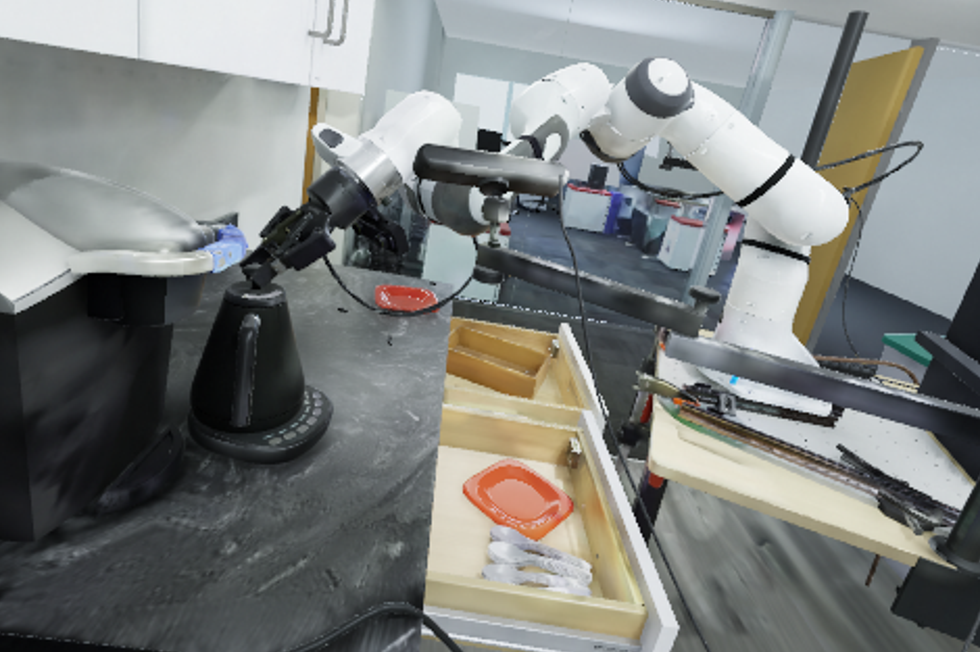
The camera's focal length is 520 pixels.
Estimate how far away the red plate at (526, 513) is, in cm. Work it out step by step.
Actual span: about 15.4 cm
Edge pixels: (481, 470), (555, 526)
Span in pixels = sqrt((555 - 481)^2 + (526 - 470)^2) = 93 px
Distance = focal length * actual span / span in pixels = 520 * 15.4 / 93 = 86.1 cm
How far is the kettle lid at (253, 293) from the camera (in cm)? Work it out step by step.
Actual span: about 7.2 cm
Edge pixels: (225, 290), (285, 297)
Span in pixels = sqrt((285 - 225)^2 + (297 - 290)^2) = 60 px
Distance = focal length * actual span / span in pixels = 520 * 7.2 / 60 = 62.4 cm
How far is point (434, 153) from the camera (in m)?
0.553
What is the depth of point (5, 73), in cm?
65.0
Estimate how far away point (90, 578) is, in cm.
47.2
